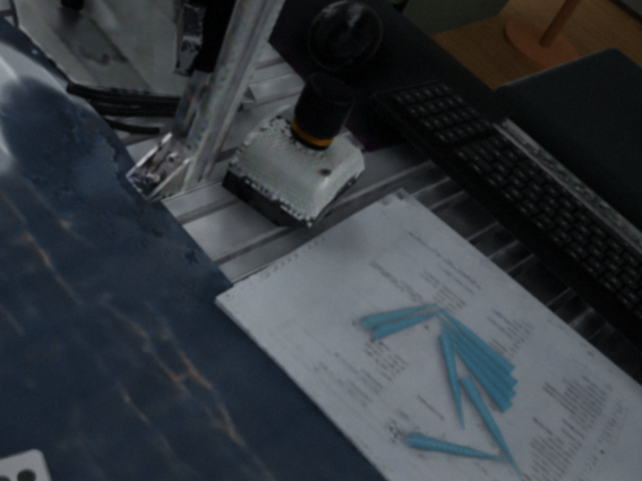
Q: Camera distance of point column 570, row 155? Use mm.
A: 1403 millimeters.
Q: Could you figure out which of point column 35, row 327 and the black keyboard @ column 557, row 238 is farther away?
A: The black keyboard @ column 557, row 238.
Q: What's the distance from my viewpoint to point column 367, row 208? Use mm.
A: 654 millimeters.
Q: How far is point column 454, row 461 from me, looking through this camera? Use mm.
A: 519 millimeters.
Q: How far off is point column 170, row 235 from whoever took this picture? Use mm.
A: 560 millimeters.
